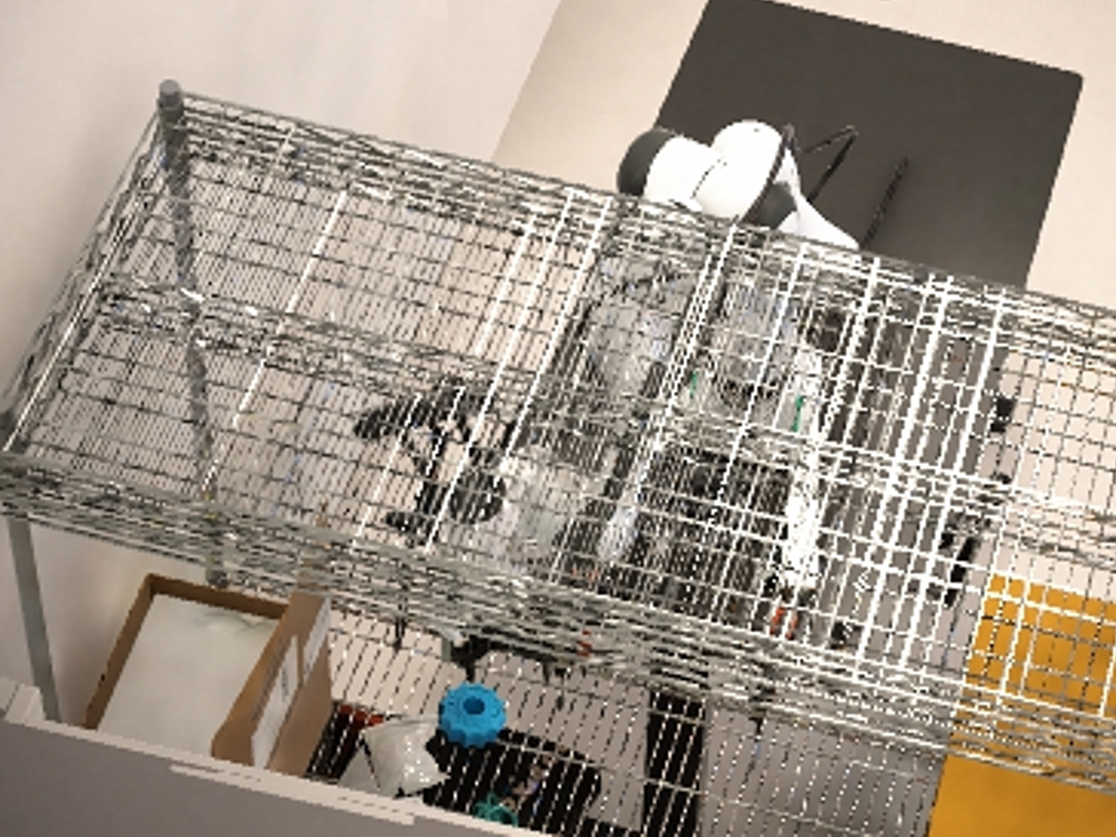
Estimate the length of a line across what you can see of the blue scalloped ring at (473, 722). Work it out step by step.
Actual size ≈ 8.4 cm
Opposite edges: (438, 715), (505, 715)
Size in the image = 505 − 438 = 67 px
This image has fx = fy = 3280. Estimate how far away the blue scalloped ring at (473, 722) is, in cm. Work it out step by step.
Distance from the camera = focal length × actual size / size in the image = 3280 × 8.4 / 67 = 411.2 cm
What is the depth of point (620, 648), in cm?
326.1
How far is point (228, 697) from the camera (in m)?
3.940
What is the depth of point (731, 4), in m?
5.016
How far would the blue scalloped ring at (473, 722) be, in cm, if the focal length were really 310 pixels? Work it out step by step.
Distance from the camera = focal length × actual size / size in the image = 310 × 8.4 / 67 = 38.9 cm
